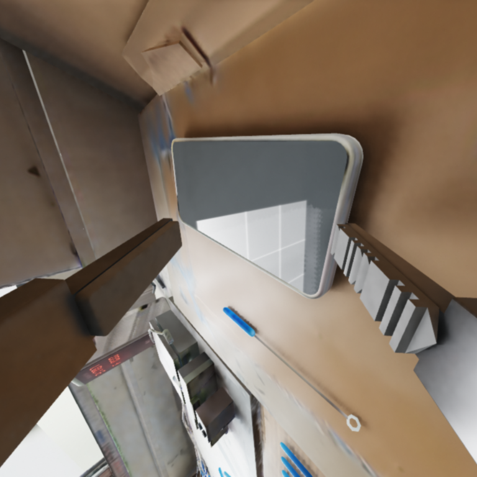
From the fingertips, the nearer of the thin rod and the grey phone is the grey phone.
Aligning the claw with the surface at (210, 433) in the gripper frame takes 5.4 centimeters to the left and 28.4 centimeters down.
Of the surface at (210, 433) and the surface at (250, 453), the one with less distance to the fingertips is the surface at (210, 433).
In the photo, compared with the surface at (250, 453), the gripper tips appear higher.
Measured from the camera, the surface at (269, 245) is 11.8 centimeters away.
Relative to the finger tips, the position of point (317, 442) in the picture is lower.
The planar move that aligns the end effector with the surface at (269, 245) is 0.7 centimeters to the right and 2.1 centimeters down.
